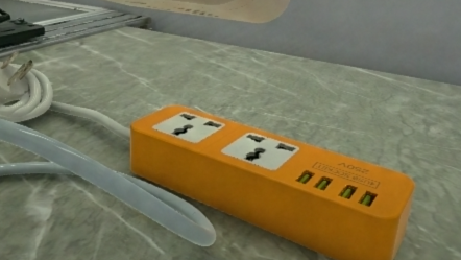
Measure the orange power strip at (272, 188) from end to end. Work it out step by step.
Physical size ≈ 15.6 cm
Opposite edges: (130, 144), (405, 229)
Apparent size = √((405 - 130)² + (229 - 144)²) = 288 px
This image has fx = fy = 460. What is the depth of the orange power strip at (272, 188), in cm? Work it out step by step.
Depth = focal length × physical size / apparent size = 460 × 15.6 / 288 = 24.9 cm
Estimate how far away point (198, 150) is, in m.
0.253
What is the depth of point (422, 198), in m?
0.274
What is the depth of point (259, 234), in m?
0.237
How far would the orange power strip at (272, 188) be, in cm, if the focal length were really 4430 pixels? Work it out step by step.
Depth = focal length × physical size / apparent size = 4430 × 15.6 / 288 = 240.0 cm
